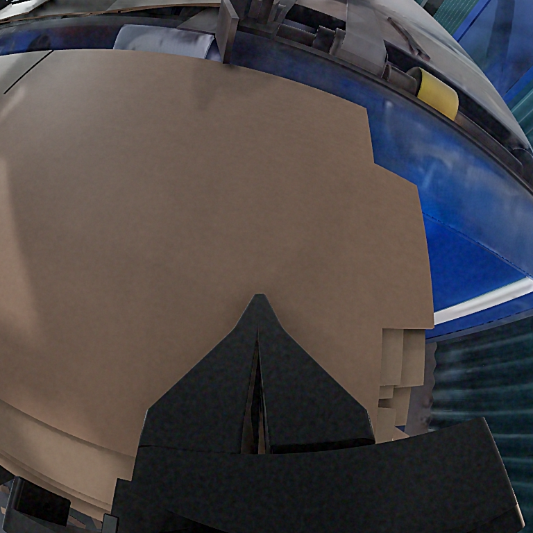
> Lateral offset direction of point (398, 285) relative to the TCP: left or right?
right
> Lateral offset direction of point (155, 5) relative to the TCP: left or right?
left
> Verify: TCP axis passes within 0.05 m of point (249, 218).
yes
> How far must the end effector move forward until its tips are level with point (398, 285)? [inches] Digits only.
0.9
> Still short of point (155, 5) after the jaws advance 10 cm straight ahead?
yes
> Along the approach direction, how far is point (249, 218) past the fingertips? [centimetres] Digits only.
3.9
